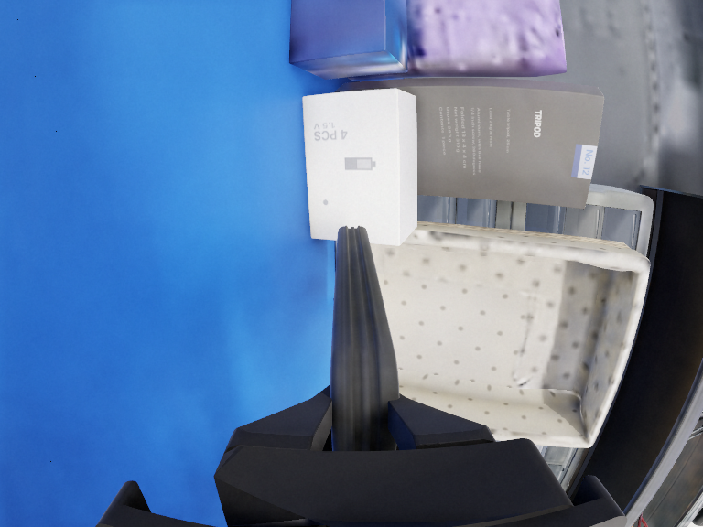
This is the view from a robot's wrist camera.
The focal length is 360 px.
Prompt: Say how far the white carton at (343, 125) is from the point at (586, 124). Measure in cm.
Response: about 23.5 centimetres

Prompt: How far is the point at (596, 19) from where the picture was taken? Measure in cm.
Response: about 42.8 centimetres

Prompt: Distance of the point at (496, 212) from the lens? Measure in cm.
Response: about 41.5 centimetres

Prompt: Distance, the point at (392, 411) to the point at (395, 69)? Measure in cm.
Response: about 29.4 centimetres

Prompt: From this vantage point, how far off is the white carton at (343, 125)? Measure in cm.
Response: about 29.9 centimetres

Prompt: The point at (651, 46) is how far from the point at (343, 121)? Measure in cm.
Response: about 59.9 centimetres

